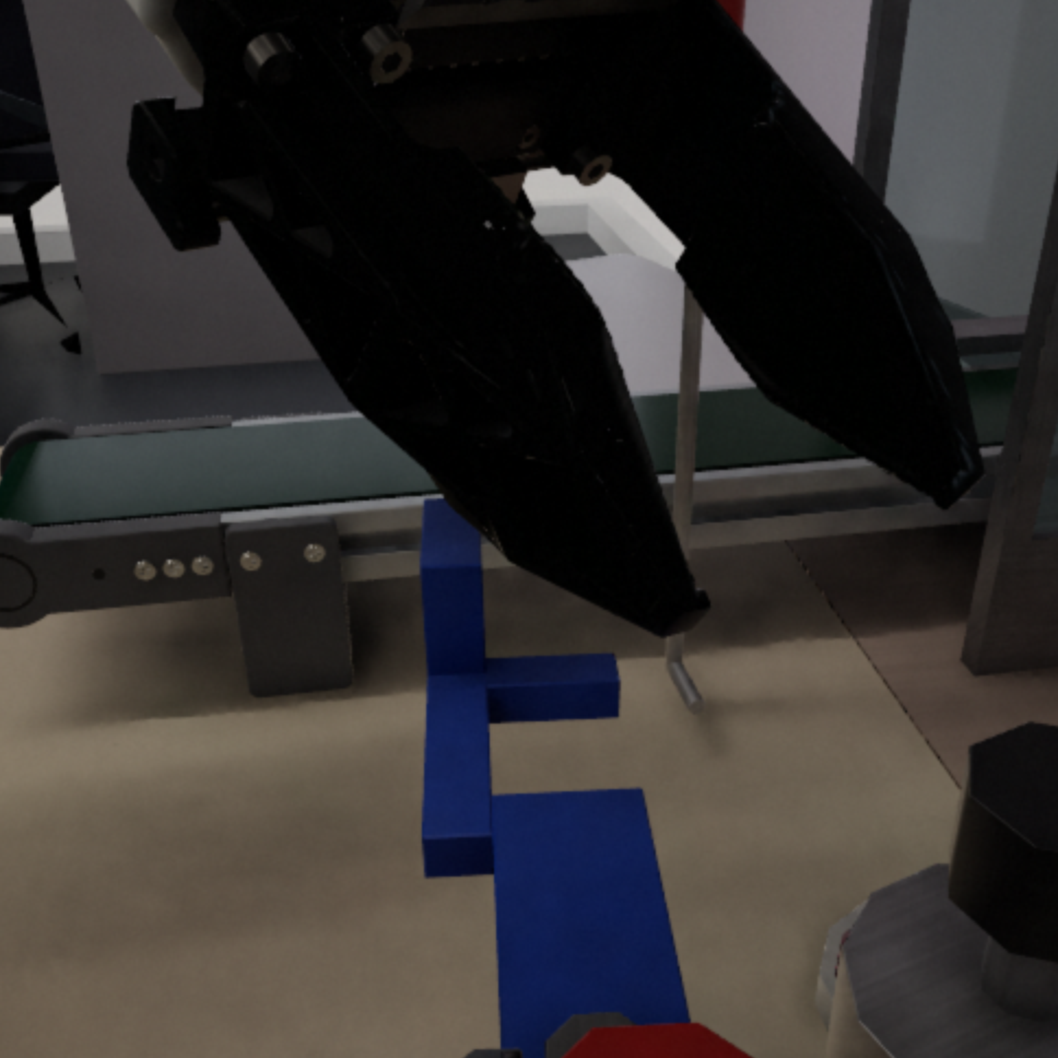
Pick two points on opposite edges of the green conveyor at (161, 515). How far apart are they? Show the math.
Actual size ≈ 16.0 cm
Endpoints: (0, 473), (392, 577)
Size in pixels = √((392 - 0)² + (577 - 473)²) = 406 px
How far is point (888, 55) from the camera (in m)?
0.50
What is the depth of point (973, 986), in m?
0.13
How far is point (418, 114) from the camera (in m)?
0.15
